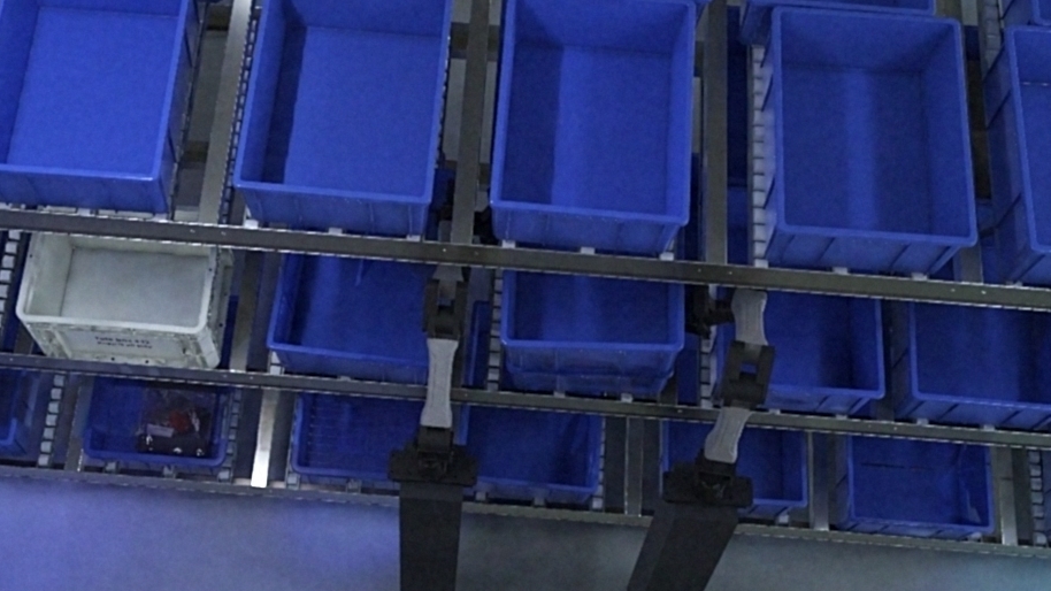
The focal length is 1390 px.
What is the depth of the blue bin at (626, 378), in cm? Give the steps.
Physical size ~ 34.5 cm
Opposite edges: (511, 375), (666, 379)
Size in the image = sqrt((666 - 511)**2 + (379 - 375)**2) = 155 px
Distance from the camera = focal length * physical size / size in the image = 1390 * 34.5 / 155 = 309.4 cm
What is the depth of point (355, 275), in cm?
329.4
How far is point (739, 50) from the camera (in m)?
3.545
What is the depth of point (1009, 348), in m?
3.261
